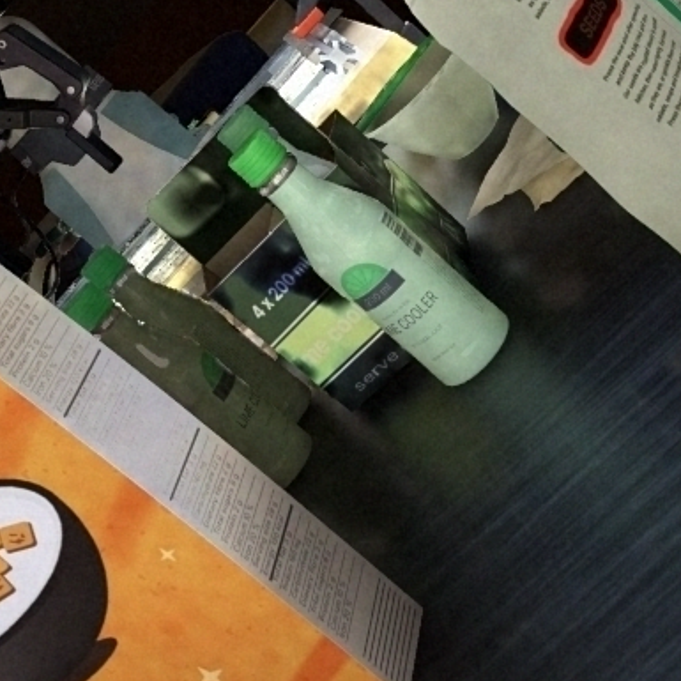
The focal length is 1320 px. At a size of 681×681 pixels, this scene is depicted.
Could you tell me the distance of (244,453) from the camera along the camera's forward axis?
0.767 m

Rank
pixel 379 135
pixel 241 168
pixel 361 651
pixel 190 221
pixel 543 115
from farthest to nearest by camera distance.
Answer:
pixel 379 135 → pixel 190 221 → pixel 241 168 → pixel 361 651 → pixel 543 115

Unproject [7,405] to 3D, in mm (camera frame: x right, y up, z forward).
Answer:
(-118, -23, 468)

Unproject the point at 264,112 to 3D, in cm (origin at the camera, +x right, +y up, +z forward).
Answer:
(-4.3, 13.0, 74.6)

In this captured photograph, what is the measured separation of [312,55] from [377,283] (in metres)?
0.654

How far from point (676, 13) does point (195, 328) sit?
0.394m

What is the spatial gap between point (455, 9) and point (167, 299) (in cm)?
40.6

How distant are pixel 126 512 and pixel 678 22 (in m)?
0.282

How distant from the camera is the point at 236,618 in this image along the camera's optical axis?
20.04 inches

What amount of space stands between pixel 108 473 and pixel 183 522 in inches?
1.30

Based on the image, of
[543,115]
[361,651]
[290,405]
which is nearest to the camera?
[543,115]

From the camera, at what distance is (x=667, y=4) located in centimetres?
50.8

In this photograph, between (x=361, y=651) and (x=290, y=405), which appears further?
(x=290, y=405)

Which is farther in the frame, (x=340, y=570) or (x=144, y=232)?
(x=144, y=232)

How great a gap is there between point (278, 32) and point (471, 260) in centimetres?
122.7

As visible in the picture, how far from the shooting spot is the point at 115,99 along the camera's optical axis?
4.244ft

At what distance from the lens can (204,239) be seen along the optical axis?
2.575 feet

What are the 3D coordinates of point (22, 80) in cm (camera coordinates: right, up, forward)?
(-30.5, 24.9, 124.8)

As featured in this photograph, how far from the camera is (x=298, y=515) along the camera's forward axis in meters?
0.534

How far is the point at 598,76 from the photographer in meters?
0.465

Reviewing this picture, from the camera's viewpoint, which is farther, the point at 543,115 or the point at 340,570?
the point at 340,570

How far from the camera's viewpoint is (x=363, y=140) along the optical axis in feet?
2.617

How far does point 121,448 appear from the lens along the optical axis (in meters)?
0.484
